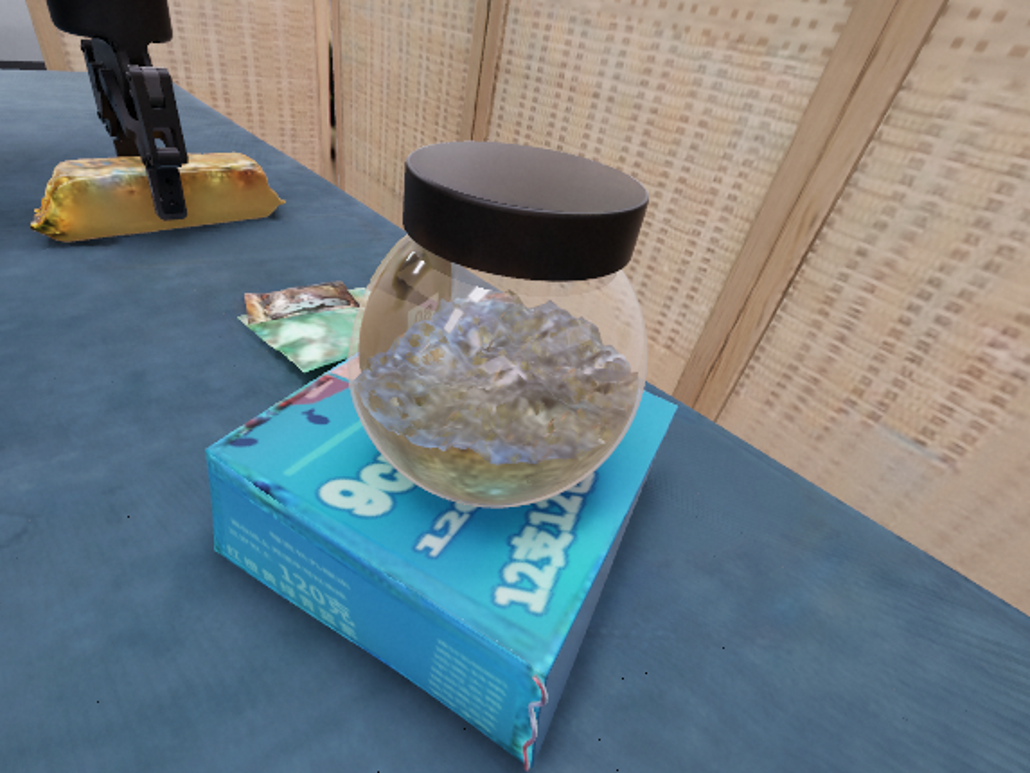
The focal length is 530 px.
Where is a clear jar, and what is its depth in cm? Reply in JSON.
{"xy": [457, 355], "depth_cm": 13.4}
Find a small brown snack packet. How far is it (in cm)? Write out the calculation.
Position in the image: (277, 308)
Opposite edges: (246, 308), (350, 294)
Size in pixels = √((350 - 246)² + (308 - 294)²) = 105 px
Physical size ≈ 7.2 cm
Distance from the camera = focal length · physical size / size in pixels = 530 · 7.2 / 105 = 36.3 cm
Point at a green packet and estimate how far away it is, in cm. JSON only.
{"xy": [310, 333], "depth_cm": 33.4}
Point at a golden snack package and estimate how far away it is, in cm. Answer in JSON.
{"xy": [79, 187], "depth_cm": 39.2}
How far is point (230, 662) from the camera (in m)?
0.183
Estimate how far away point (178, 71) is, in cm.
99.4
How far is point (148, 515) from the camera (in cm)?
22.6
